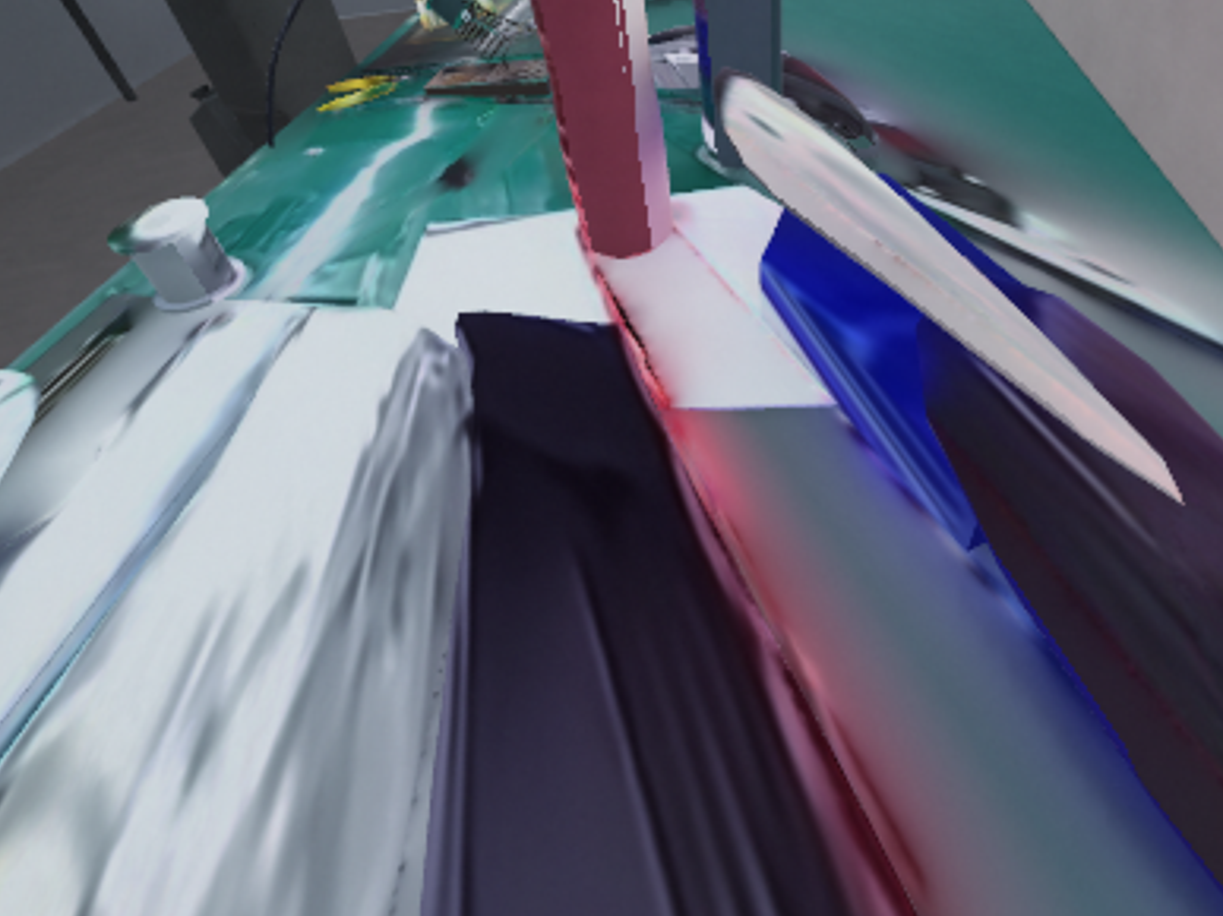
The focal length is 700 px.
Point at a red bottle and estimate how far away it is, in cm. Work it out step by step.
Pixel: (592, 67)
Endpoints: (537, 31), (644, 6)
Apparent span = √((644 - 537)² + (31 - 6)²) = 110 px
True span ≈ 6.5 cm
Depth = focal length · true span / apparent span = 700 · 6.5 / 110 = 41.4 cm
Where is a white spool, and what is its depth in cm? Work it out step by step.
Pixel: (162, 254)
Endpoints: (146, 208), (209, 305)
Apparent span = √((209 - 146)² + (305 - 208)²) = 116 px
True span ≈ 9.3 cm
Depth = focal length · true span / apparent span = 700 · 9.3 / 116 = 56.1 cm
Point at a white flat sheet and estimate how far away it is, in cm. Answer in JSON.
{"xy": [652, 298], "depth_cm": 47.9}
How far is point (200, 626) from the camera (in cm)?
33.1
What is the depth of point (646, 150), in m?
0.461
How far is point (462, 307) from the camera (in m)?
0.505
